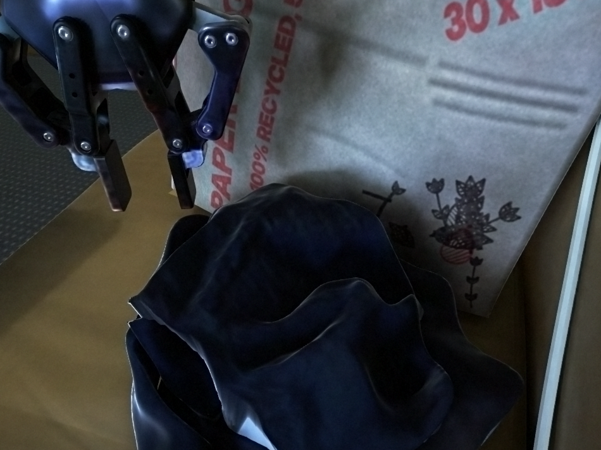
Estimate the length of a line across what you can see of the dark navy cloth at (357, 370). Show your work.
Physical size ≈ 20.8 cm
Edges: (131, 370), (516, 370)
Apparent size = 516 − 131 = 385 px
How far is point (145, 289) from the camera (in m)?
0.231
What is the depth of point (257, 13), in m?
0.294
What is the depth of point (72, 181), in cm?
143.6
